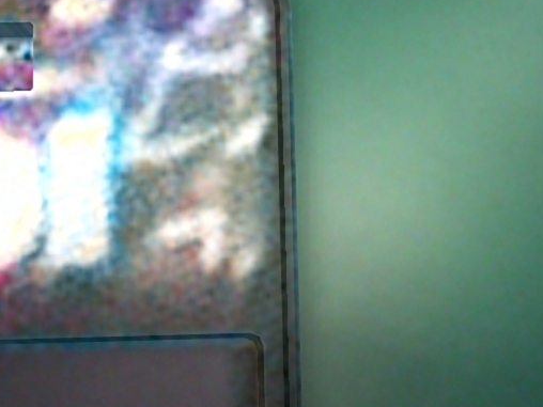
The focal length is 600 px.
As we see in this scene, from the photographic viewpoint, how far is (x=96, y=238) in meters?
0.091

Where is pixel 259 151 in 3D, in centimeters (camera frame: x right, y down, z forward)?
(-0.2, -0.8, 9.1)

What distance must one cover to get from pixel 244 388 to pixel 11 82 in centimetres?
6.1

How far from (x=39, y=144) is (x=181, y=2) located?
0.031 metres

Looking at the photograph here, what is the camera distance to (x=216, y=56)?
9.2cm

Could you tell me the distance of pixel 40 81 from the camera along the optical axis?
0.304 ft

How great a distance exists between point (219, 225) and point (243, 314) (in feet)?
0.045

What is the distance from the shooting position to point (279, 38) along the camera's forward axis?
0.302 ft

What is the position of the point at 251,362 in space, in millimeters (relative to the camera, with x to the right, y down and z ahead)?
(-3, 24, 91)

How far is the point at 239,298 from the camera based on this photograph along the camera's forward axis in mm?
89

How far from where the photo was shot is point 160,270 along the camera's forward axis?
90mm

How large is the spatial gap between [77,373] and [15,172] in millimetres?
32

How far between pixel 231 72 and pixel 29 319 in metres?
0.048

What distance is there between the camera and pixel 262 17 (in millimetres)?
93

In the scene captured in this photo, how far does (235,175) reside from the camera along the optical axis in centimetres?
9.1

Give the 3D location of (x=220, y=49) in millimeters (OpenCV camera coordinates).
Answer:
(-8, -24, 92)

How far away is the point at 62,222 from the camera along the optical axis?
0.298 feet
